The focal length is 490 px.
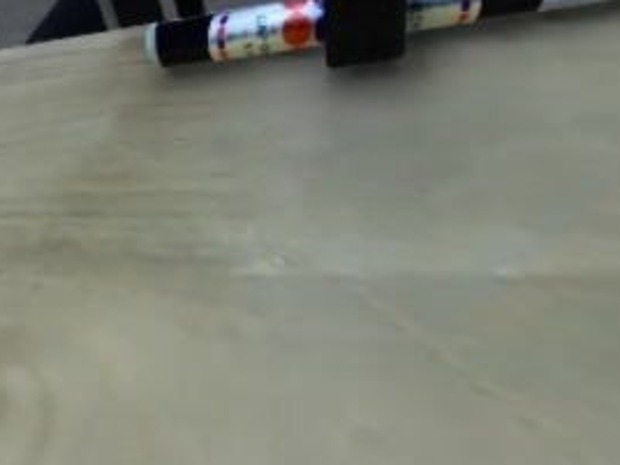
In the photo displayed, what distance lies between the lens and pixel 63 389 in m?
0.088

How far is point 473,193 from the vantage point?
0.395 ft

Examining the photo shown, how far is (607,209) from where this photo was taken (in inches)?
4.54

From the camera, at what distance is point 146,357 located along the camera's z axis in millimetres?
93

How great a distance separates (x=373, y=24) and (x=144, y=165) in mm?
74

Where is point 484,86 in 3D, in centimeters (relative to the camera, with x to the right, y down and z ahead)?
(4.1, -3.8, 14.7)

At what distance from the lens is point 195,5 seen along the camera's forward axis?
149.9 cm

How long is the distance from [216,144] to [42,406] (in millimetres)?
84

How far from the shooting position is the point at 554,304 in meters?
0.101

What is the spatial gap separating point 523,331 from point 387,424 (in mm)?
29

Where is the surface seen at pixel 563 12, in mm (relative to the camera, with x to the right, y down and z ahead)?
(66, -63, 169)

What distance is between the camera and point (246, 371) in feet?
0.301

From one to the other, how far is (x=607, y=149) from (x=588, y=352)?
0.053 m

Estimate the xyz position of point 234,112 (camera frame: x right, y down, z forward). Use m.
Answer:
(-0.026, -0.037, 0.151)

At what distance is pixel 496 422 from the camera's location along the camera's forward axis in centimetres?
8.6

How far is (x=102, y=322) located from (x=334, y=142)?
0.075m

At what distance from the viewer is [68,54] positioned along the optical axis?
19.4 cm
